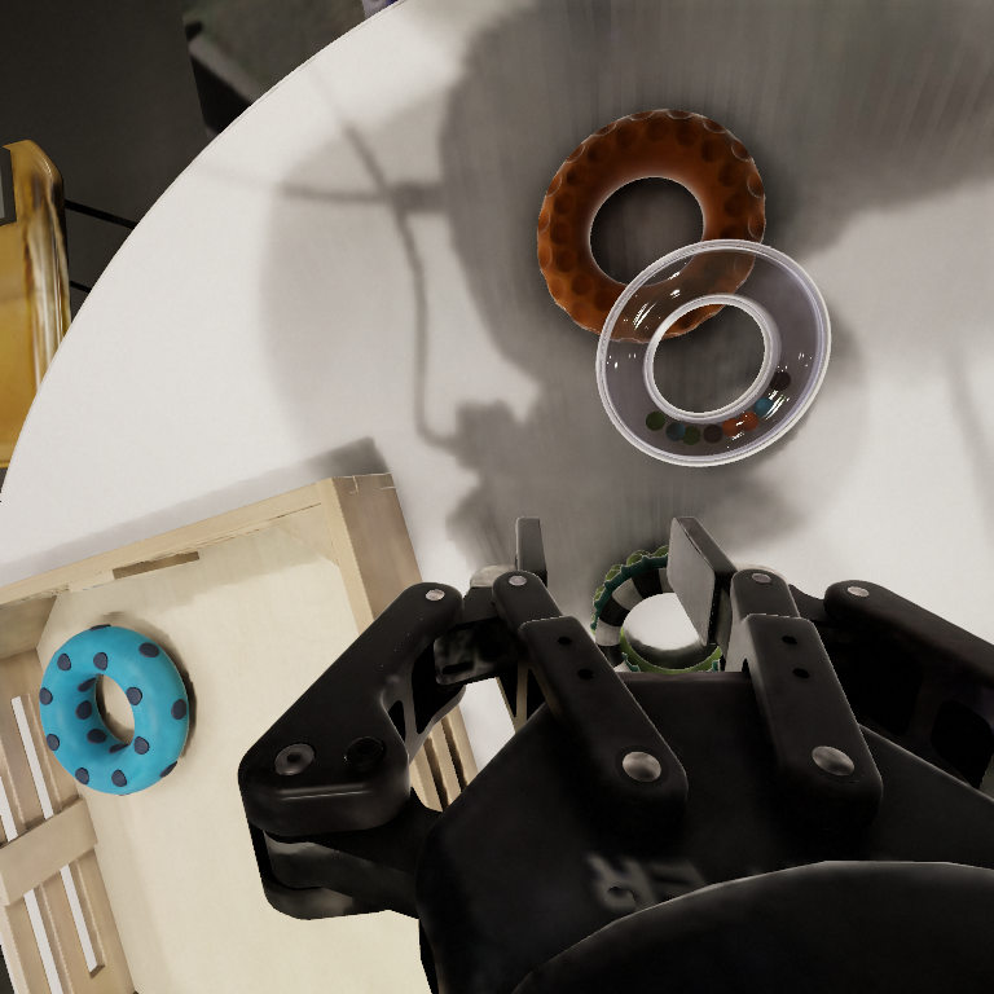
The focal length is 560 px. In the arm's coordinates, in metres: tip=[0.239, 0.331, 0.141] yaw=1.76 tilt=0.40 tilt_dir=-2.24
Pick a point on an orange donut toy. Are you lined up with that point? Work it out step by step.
Orange donut toy: at (608, 157)
Going straight down, the gripper lands at: (619, 514)
Gap right in the picture ≈ -0.004 m
Gap up in the picture ≈ 0.142 m
Picture right, in the arm's axes = (cos(yaw), sin(yaw)) = (cos(1.76), sin(1.76)) = (-0.188, 0.982)
Picture up, in the arm's axes = (-sin(yaw), cos(yaw)) = (-0.982, -0.188)
Move = gap right · picture right + gap up · picture up = -0.004 · (-0.188, 0.982) + 0.142 · (-0.982, -0.188) = (-0.139, -0.031) m
Target = tip + move = (0.239, 0.331) + (-0.139, -0.031) = (0.100, 0.300) m
Length of the move = √((-0.139)² + (-0.031)²) = 0.142 m
Lined up (within 0.02 m)? 0.142 ≥ 0.02, so no
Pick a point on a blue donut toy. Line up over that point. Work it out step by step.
Blue donut toy: at (166, 699)
Going straight down, the gripper lands at: (619, 514)
Gap right in the picture ≈ -0.239 m
Gap up in the picture ≈ -0.104 m
Picture right, in the arm's axes = (cos(yaw), sin(yaw)) = (cos(1.76), sin(1.76)) = (-0.188, 0.982)
Picture up, in the arm's axes = (-sin(yaw), cos(yaw)) = (-0.982, -0.188)
Move = gap right · picture right + gap up · picture up = -0.239 · (-0.188, 0.982) + (-0.104) · (-0.982, -0.188) = (0.147, -0.215) m
Target = tip + move = (0.239, 0.331) + (0.147, -0.215) = (0.386, 0.116) m
Length of the move = √(0.147² + (-0.215)²) = 0.260 m
Lined up to begin with (within 0.02 m)? 0.260 ≥ 0.02, so no
